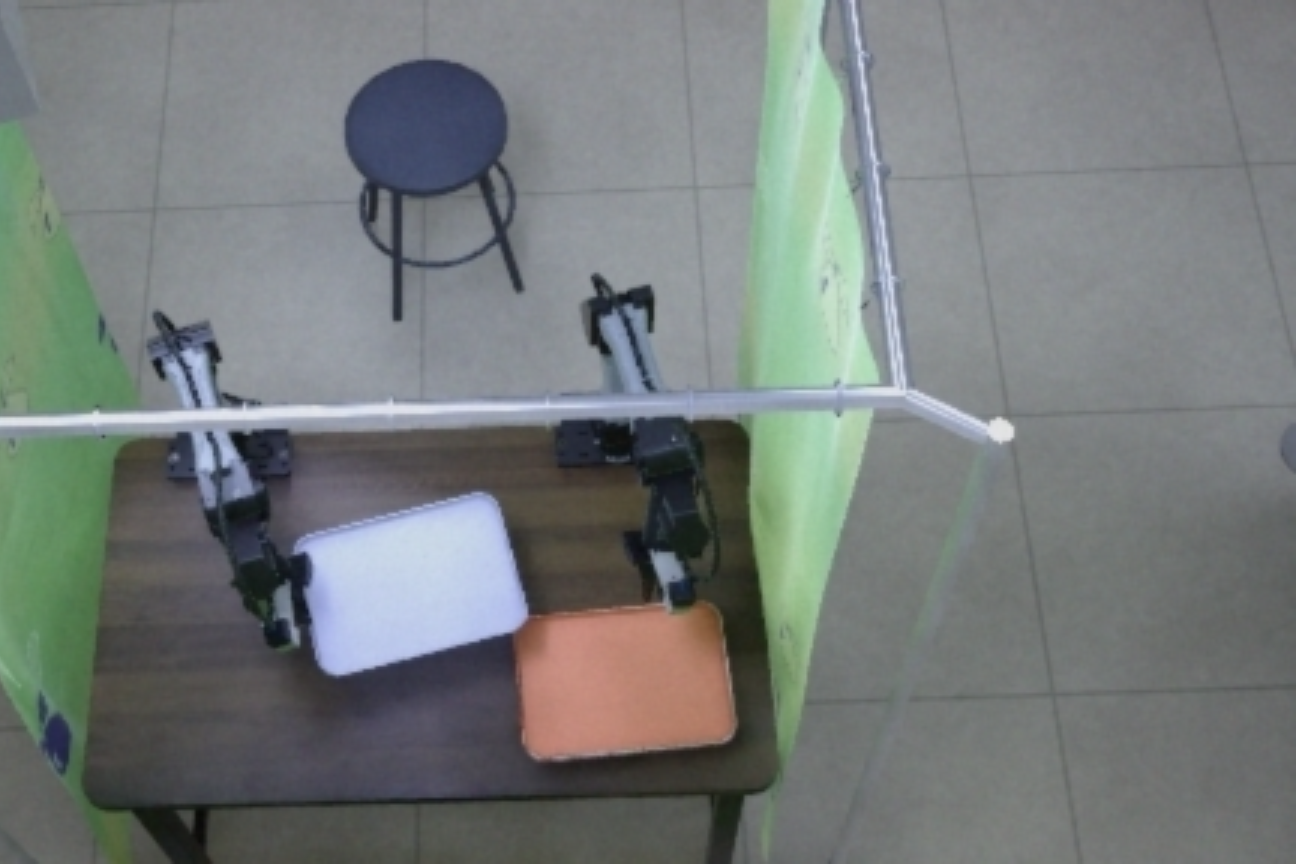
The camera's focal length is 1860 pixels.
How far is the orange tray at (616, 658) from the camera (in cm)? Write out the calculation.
Physical size ≈ 30.7 cm
Edges: (519, 688), (725, 669)
Size in the image = sqrt((725 - 519)^2 + (688 - 669)^2) = 207 px
Distance = focal length * physical size / size in the image = 1860 * 30.7 / 207 = 275.9 cm
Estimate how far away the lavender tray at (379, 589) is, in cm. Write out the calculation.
Physical size ≈ 30.3 cm
Edges: (309, 609), (512, 558)
Size in the image = sqrt((512 - 309)^2 + (609 - 558)^2) = 209 px
Distance = focal length * physical size / size in the image = 1860 * 30.3 / 209 = 269.7 cm
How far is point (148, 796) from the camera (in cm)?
272.1
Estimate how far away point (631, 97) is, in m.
4.218
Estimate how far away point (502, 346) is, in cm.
392.1
